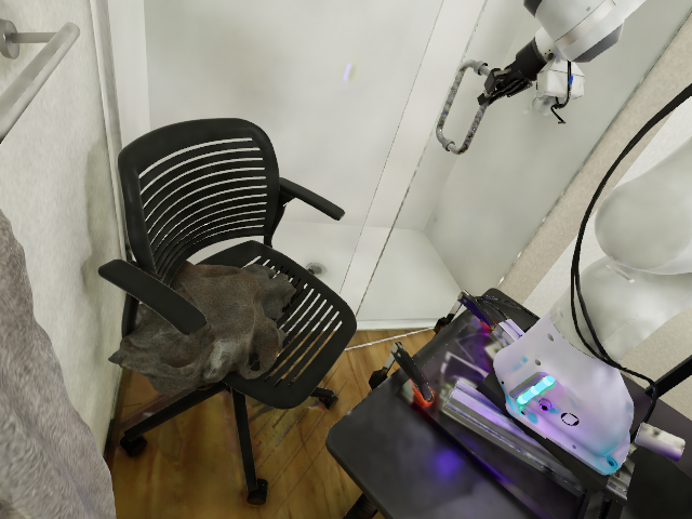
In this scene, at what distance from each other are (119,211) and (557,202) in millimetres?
1552

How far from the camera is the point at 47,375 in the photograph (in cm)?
27.8

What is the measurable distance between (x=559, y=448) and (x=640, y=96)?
4.122 feet

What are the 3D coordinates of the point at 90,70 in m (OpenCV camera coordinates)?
(-0.512, -0.378, 0.780)

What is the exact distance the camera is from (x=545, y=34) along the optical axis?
77.0 centimetres

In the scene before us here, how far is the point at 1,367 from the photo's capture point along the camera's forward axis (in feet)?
0.723

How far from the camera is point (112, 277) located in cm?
71.9

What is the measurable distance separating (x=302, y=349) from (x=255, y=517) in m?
0.529

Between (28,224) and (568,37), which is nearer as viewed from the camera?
(28,224)

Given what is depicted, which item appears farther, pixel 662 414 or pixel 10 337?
pixel 662 414

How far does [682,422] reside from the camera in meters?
0.783

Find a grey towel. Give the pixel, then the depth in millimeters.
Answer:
[174, 358], 845 millimeters

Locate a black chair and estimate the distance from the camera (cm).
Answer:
[150, 268], 78.7 cm

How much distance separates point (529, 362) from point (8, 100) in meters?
0.668

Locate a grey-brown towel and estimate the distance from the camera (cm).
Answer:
[240,302], 91.9 cm

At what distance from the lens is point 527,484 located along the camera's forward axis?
1.878 feet

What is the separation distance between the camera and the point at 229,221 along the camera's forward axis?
107.2 centimetres

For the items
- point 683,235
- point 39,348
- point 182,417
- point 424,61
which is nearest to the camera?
point 39,348

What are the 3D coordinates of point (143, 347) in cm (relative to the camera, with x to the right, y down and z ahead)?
(-43.5, 18.9, 83.7)

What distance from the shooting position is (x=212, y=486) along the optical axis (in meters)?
1.123
